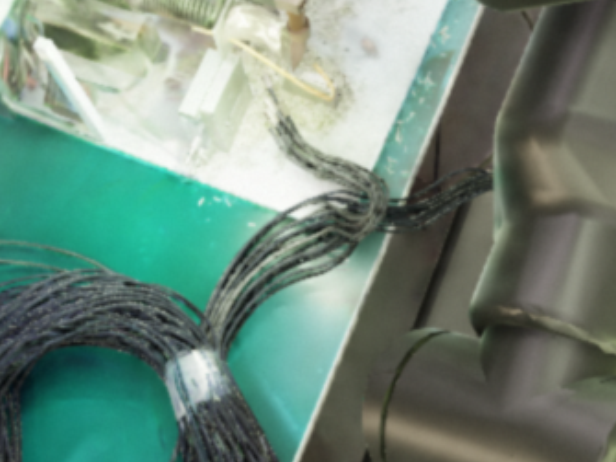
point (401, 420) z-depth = 50.4cm.
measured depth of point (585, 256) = 47.8cm.
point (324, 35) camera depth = 104.1cm.
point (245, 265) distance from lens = 96.3cm.
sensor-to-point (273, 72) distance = 103.0cm.
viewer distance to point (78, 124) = 103.0cm.
